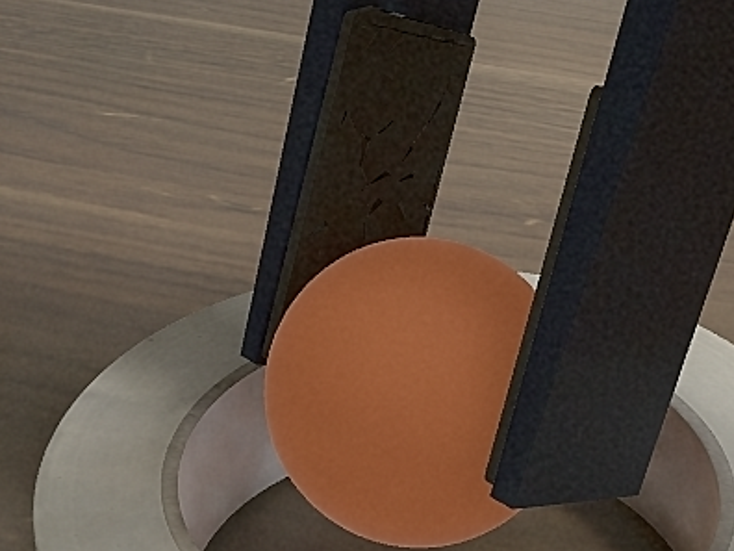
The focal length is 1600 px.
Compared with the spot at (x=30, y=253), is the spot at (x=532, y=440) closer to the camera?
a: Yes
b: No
a
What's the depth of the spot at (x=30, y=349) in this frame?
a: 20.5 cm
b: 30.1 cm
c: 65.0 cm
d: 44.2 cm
b
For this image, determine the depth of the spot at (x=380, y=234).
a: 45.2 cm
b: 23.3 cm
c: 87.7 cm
b
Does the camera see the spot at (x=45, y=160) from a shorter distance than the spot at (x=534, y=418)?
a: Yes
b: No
b
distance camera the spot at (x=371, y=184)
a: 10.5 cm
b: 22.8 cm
b
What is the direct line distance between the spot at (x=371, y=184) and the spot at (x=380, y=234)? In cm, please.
0.8 cm
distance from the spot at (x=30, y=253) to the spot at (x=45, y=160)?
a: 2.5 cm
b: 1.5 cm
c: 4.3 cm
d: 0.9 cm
c
